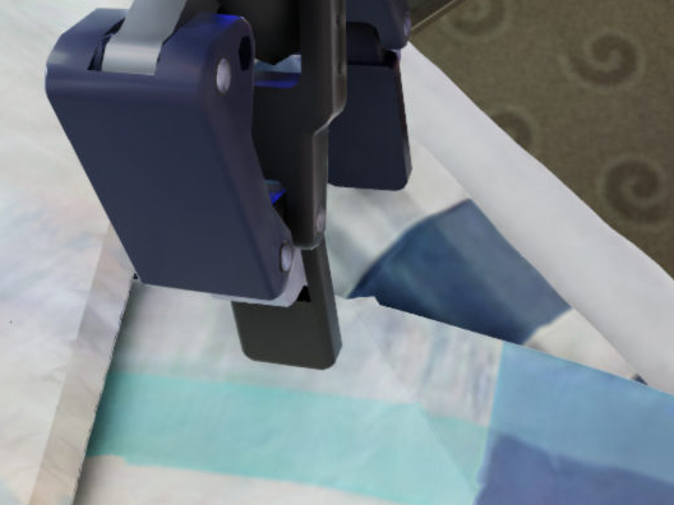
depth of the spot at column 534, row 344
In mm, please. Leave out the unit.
359
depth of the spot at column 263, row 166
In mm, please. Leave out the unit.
264
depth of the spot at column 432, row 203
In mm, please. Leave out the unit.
372
